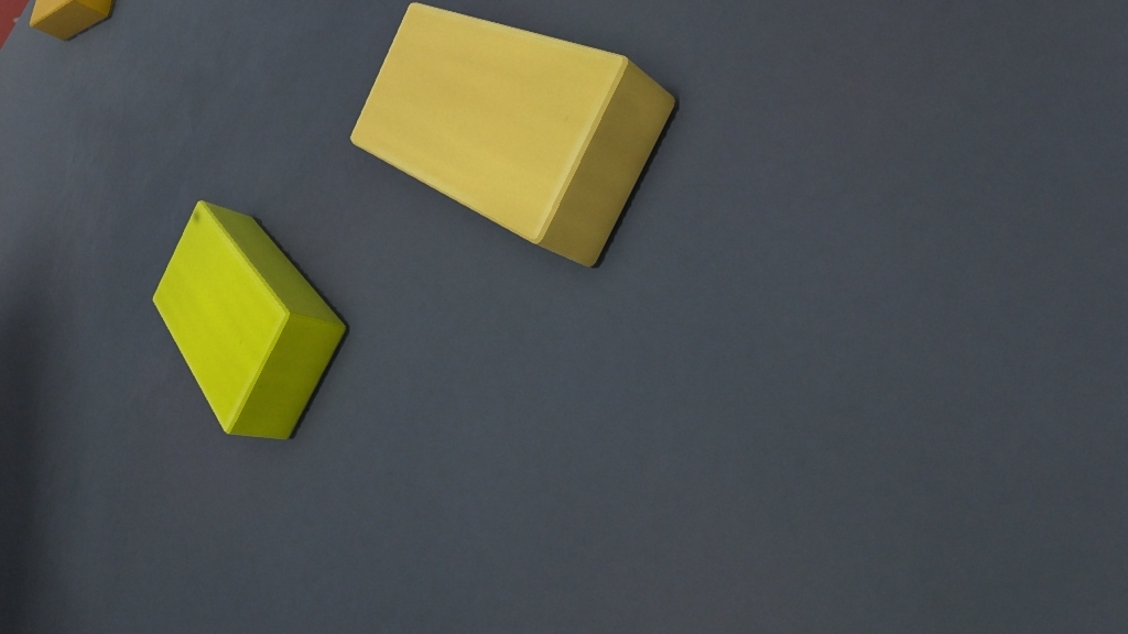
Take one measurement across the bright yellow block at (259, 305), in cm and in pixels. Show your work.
Actual span ≈ 3.3 cm
Opposite edges: (188, 366), (299, 272)
Span in pixels = √((299 − 188)² + (366 − 272)²) = 145 px
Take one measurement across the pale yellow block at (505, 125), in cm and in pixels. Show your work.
Actual span ≈ 3.0 cm
Opposite edges: (466, 205), (550, 37)
Span in pixels = √((550 − 466)² + (205 − 37)²) = 188 px
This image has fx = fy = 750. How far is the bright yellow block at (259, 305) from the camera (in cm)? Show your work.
Distance from the camera = focal length × actual span ÷ span in pixels = 750 × 3.3 ÷ 145 = 17.1 cm
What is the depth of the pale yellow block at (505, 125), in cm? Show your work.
Distance from the camera = focal length × actual span ÷ span in pixels = 750 × 3.0 ÷ 188 = 12.0 cm
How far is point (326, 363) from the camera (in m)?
0.163
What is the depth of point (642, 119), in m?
0.115
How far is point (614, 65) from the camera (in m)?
0.108
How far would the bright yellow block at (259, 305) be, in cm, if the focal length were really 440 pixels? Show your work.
Distance from the camera = focal length × actual span ÷ span in pixels = 440 × 3.3 ÷ 145 = 10.0 cm
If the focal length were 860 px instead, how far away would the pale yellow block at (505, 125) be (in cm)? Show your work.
Distance from the camera = focal length × actual span ÷ span in pixels = 860 × 3.0 ÷ 188 = 13.7 cm
